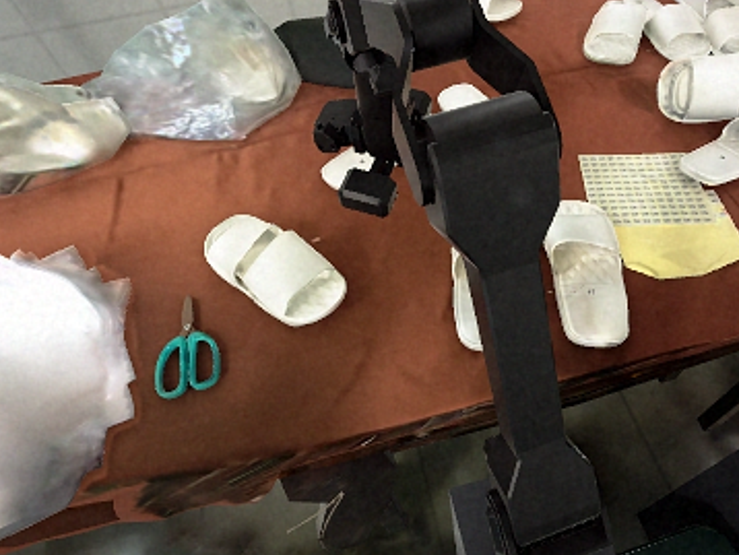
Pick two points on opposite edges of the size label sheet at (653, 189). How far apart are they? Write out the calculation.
Actual size: about 17.0 cm
Edges: (586, 191), (701, 188)
Size in pixels = sqrt((701 - 586)^2 + (191 - 188)^2) = 115 px
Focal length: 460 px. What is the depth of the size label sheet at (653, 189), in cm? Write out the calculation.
Depth = focal length * actual size / size in pixels = 460 * 17.0 / 115 = 68.0 cm
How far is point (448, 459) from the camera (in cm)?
126.6
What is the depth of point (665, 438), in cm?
125.5
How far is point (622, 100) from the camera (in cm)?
84.5
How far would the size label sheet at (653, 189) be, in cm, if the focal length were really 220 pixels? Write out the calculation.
Depth = focal length * actual size / size in pixels = 220 * 17.0 / 115 = 32.5 cm
